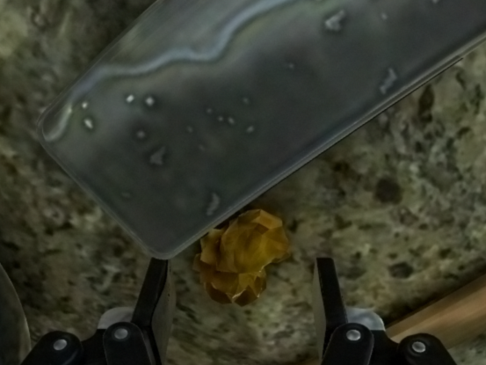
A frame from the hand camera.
How far do the fingertips need to slide left or right to match up with point (387, 134)? (Unit: inches) No need to be exact.

right by 2 inches

What's the fingertip-to-target distance if the target is point (61, 317)? (Unit: inches) No need to be exact.

4 inches

Up or down from the gripper's aim in the wrist cam: how far to point (387, 134)? (Unit: inches) No need to be exact.

up by 2 inches

Camera-to-point (387, 134) range? (Unit: inches) No need to be exact.

6 inches

